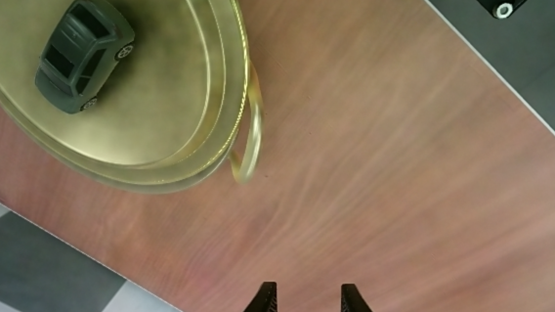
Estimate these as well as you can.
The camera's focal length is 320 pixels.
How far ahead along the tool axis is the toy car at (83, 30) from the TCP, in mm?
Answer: 26 millimetres
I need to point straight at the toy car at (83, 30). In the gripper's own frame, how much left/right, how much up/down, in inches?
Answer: 3.9 inches to the left / 4.8 inches up
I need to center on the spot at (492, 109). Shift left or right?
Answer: right
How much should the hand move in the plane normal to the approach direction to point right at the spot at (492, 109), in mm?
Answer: 127 millimetres to the right / 81 millimetres up
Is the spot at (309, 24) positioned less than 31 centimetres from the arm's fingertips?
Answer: yep
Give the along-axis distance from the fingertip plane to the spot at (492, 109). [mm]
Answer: 93 millimetres
